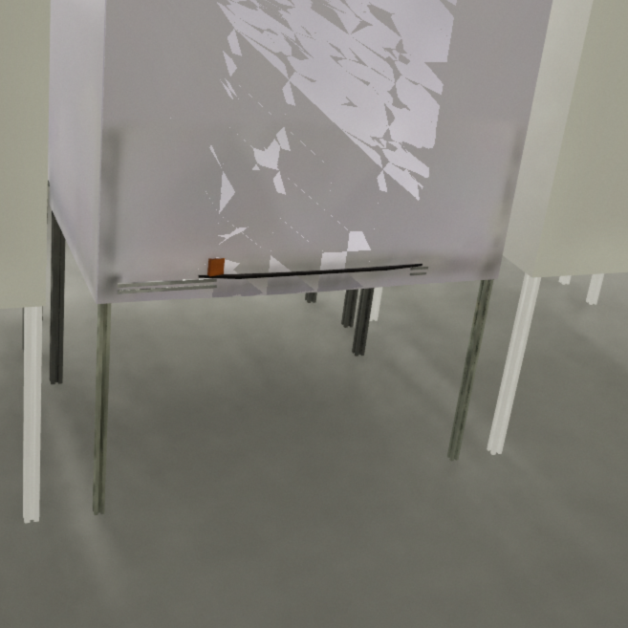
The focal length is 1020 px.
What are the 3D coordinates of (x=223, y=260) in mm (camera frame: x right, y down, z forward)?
(-248, -147, 2811)

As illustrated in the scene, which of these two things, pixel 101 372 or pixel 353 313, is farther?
pixel 353 313

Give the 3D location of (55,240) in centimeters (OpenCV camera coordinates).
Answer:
(-85.5, -24.5, 344.1)

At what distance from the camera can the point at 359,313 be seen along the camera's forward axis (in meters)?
4.077

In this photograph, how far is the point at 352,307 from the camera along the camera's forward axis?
432.9 centimetres

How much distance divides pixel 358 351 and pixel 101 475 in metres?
1.408

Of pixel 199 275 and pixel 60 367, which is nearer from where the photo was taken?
pixel 199 275

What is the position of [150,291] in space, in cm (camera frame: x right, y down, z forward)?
(-43.7, -6.2, 277.1)

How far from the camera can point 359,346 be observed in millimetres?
4114

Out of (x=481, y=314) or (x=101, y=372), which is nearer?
(x=101, y=372)

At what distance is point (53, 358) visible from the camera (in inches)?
142.93

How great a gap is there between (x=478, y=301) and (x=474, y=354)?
0.189 m

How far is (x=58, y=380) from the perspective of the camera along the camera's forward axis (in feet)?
12.066

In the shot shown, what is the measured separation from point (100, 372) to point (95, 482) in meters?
0.362

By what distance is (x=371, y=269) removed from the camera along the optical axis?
9.820ft

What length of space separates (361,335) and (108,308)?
1.540m

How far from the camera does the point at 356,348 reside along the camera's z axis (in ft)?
13.506

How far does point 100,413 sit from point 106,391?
71 mm

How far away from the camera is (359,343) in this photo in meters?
4.107

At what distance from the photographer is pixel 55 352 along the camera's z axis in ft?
11.931

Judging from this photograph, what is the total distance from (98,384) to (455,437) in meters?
1.252

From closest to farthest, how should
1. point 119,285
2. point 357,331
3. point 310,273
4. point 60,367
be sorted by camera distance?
1. point 119,285
2. point 310,273
3. point 60,367
4. point 357,331

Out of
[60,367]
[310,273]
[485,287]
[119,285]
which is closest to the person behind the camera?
[119,285]
